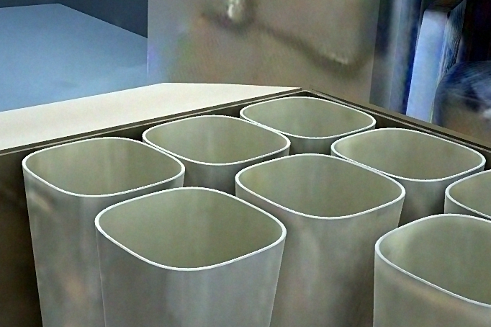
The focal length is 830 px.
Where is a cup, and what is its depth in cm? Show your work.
Position in the image: (213, 300)
Edges: (100, 280), (277, 280)
Apparent span = 277 − 100 = 177 px
Actual span ≈ 11.1 cm
Distance from the camera = focal length × actual span ÷ apparent span = 830 × 11.1 ÷ 177 = 52.1 cm
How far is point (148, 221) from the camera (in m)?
0.574
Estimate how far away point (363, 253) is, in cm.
57.1
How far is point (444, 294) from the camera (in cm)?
46.0
